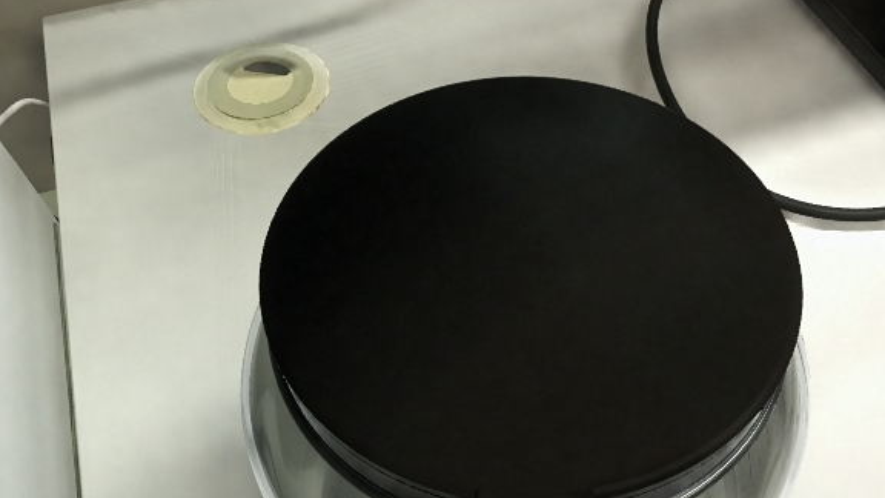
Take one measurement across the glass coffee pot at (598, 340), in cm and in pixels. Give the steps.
Actual size ≈ 12.8 cm
Opposite edges: (246, 440), (806, 440)
Size in the image = 806 - 246 = 560 px
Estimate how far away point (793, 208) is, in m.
0.41
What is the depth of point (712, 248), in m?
0.17
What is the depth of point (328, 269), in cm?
16.7
